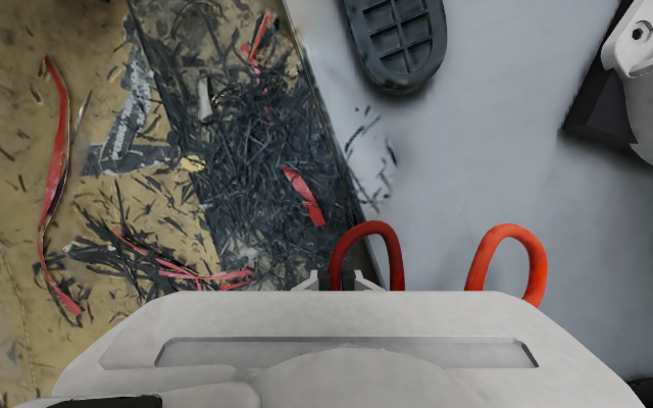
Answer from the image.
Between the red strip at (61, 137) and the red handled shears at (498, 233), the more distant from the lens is the red strip.
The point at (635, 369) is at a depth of 262 millimetres.
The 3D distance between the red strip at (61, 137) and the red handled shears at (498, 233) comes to 449 millimetres.
